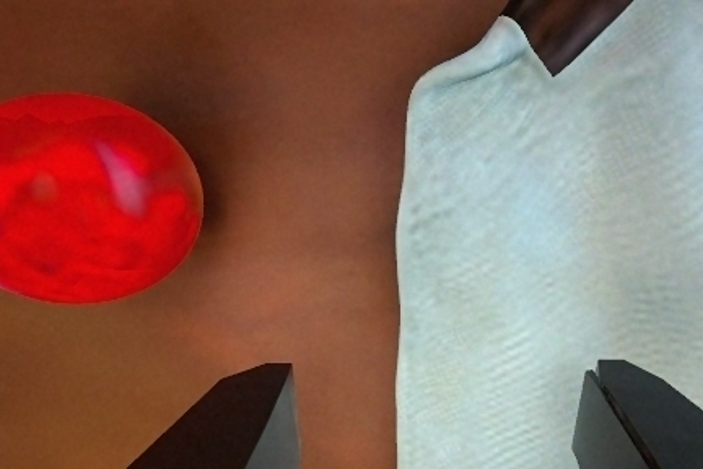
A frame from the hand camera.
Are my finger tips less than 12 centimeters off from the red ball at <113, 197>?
Yes
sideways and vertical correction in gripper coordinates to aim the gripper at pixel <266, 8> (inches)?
Left 1.6 inches and up 2.8 inches
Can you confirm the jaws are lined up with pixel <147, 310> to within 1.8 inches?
No
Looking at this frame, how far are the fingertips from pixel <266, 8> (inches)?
3.8 inches
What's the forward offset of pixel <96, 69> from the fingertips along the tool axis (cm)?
5.7 centimeters
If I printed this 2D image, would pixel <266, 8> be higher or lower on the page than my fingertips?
Higher
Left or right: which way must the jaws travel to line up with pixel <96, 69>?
Left
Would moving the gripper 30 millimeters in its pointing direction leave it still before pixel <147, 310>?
Yes
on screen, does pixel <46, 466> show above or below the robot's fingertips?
Below
